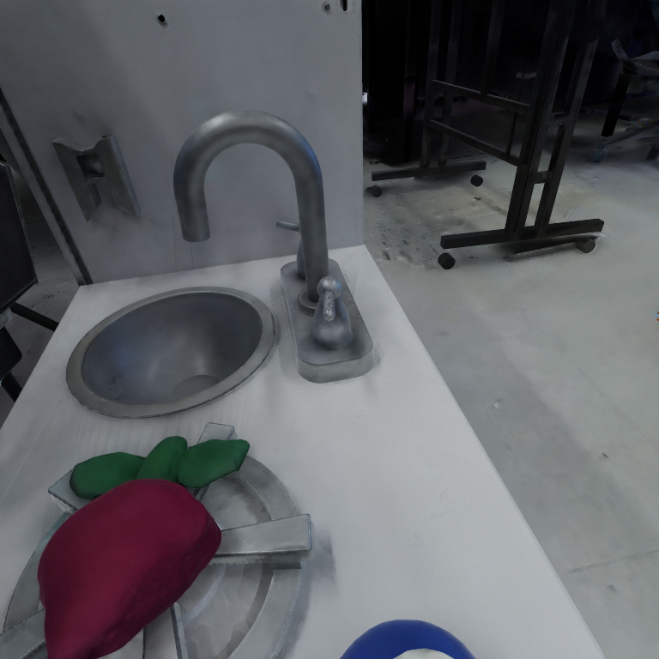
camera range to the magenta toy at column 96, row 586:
5.2 inches
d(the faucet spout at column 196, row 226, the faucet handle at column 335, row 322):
4.5 inches
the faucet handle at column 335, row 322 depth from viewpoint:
11.4 inches
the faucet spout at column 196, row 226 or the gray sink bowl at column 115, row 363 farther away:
The gray sink bowl
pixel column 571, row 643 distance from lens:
6.7 inches
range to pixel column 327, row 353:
11.8 inches
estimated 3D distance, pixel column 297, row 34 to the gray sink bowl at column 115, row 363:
12.4 inches
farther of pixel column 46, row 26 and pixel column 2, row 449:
Pixel column 46, row 26
